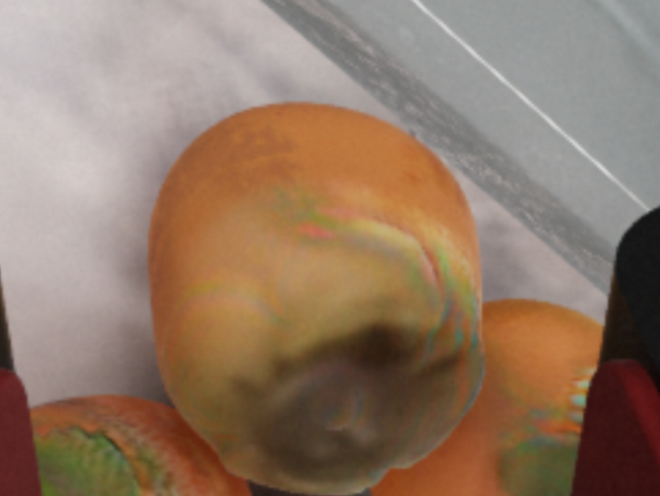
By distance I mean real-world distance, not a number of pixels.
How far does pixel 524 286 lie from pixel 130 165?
60 millimetres

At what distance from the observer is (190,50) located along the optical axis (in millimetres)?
196

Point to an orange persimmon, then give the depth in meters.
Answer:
(324,300), 0.163 meters

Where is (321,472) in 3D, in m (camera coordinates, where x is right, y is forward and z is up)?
(-0.001, 0.175, -0.026)

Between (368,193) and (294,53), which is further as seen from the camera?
(294,53)

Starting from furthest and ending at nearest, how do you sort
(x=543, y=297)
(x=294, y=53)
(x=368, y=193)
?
(x=543, y=297), (x=294, y=53), (x=368, y=193)

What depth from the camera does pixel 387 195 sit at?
0.17 m

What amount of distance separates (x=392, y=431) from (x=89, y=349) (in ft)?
0.18

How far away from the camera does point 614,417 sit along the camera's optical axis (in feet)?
0.42

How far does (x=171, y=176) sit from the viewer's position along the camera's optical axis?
0.19 m

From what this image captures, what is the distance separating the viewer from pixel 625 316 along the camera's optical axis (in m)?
0.13

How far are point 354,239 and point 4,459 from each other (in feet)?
0.17

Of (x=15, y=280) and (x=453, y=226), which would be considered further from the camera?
(x=15, y=280)

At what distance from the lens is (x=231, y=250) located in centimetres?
16.7

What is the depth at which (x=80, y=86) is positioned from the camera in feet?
0.64

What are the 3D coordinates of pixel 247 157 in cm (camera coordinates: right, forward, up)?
(-1.0, 17.6, 1.1)

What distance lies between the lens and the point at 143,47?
0.20m
